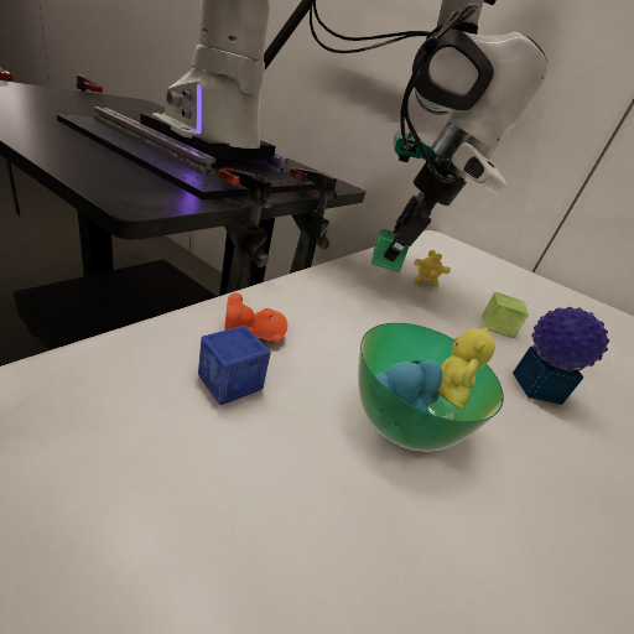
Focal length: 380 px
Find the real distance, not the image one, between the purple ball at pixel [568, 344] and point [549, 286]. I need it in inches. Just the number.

23.1

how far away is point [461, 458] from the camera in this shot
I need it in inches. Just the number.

16.0

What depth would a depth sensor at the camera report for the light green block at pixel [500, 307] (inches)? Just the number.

25.8

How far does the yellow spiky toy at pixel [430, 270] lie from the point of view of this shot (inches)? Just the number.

29.9

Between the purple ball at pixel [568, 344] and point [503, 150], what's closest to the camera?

purple ball at pixel [568, 344]

